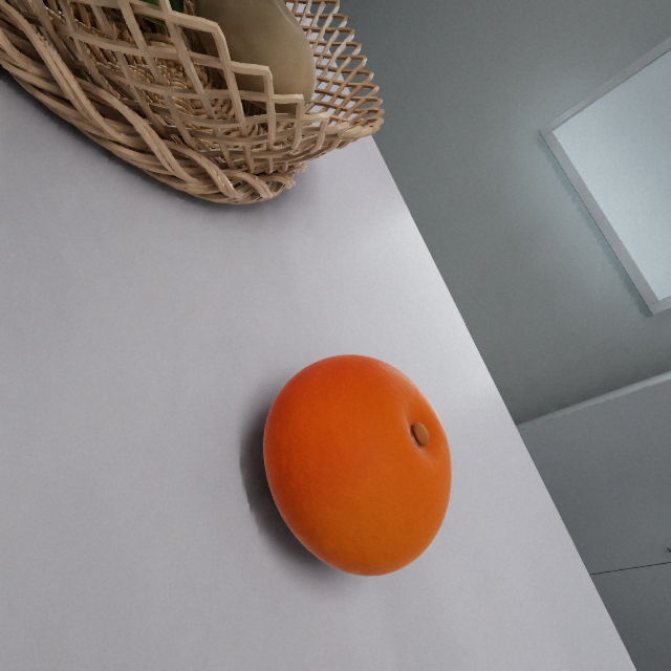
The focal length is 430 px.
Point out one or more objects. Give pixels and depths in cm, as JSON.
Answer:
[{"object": "orange fruit", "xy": [381, 501], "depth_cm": 12.2}, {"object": "wicker basket", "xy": [169, 120], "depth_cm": 17.6}]

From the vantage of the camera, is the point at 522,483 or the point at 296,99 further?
the point at 522,483

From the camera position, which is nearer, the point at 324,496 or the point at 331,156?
the point at 324,496

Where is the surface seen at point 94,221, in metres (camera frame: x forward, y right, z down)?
(0.148, -0.082, -0.039)

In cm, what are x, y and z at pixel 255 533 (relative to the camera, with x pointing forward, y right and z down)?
(14.0, -2.6, 6.4)

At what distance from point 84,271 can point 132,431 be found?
0.175 ft

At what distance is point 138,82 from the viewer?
146mm

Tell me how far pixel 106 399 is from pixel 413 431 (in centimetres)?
9.2

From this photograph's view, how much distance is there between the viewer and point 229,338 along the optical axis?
17.1 centimetres

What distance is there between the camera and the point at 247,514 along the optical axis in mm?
141

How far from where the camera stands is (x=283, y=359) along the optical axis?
190mm

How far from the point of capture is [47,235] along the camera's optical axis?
132mm

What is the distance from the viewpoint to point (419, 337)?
0.318m

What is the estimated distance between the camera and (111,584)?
0.341 feet

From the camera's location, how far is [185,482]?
0.425 ft

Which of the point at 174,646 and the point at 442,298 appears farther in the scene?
the point at 442,298

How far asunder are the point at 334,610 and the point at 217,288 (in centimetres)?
12.7

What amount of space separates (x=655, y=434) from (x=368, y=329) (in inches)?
71.75
